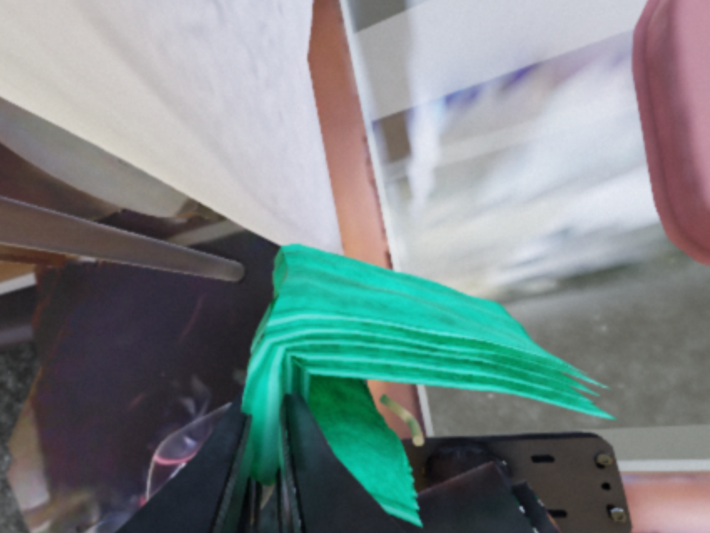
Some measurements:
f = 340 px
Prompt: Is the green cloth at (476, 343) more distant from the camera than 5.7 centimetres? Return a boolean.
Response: True

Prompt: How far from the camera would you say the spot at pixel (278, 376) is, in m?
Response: Its depth is about 0.081 metres.

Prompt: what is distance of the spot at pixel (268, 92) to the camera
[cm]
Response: About 19.7 centimetres from the camera.

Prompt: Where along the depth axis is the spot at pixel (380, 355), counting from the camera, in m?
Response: 0.107 metres.

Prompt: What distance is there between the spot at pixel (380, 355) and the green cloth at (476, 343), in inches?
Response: 1.7 inches or so.

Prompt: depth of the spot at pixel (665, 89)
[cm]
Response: About 30.3 centimetres from the camera.

